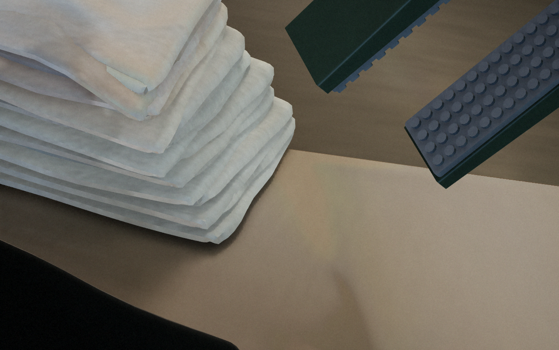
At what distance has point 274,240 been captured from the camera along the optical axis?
713 mm

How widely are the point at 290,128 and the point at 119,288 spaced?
0.589 ft

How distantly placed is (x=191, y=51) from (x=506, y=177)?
1.650 meters

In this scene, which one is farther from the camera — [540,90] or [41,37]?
[41,37]

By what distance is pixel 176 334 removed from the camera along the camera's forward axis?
47.4cm

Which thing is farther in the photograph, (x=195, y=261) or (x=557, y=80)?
(x=195, y=261)

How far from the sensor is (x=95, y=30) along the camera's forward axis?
63.0cm

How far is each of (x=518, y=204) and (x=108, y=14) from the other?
0.966 feet

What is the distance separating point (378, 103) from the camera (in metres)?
2.336

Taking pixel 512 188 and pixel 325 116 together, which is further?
pixel 325 116

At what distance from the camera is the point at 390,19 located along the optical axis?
32.0 centimetres

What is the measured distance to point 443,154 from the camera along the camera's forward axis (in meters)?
0.369

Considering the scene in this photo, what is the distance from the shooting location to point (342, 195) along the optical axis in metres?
0.763

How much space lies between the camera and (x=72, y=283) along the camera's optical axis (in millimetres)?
448

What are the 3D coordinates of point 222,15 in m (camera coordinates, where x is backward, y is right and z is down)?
(-0.730, -0.031, -0.086)

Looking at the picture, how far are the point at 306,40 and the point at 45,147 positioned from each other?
0.340 meters

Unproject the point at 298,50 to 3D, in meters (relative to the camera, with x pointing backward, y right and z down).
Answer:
(-0.335, 0.005, -0.031)

